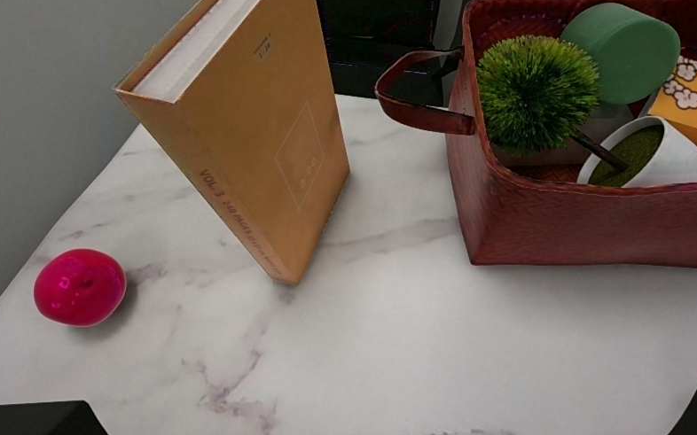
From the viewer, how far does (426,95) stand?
0.95 meters

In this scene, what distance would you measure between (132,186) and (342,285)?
333 millimetres

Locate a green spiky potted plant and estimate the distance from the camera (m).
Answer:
(519, 72), 0.305 m

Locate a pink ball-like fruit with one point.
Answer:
(99, 291)

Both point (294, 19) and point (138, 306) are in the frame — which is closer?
point (294, 19)

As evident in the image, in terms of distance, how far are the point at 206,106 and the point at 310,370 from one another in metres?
0.27

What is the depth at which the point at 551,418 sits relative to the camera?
31.4 cm

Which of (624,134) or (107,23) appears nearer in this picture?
(624,134)

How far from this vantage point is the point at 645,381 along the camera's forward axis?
0.32 meters

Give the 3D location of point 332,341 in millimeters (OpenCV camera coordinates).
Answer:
(-14, 126, 374)

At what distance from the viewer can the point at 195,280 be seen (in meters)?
0.43

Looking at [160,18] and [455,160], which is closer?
[455,160]

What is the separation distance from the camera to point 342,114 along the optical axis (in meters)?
0.54

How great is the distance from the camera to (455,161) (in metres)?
0.43

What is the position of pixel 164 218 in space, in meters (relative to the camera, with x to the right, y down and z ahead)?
(-0.234, 0.001, 0.482)

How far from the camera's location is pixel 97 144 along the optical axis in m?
1.34

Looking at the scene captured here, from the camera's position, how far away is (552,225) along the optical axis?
0.30 metres

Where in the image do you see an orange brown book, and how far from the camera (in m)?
[279,194], 0.314 m

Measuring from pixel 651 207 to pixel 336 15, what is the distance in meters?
1.00

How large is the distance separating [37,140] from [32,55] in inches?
9.63
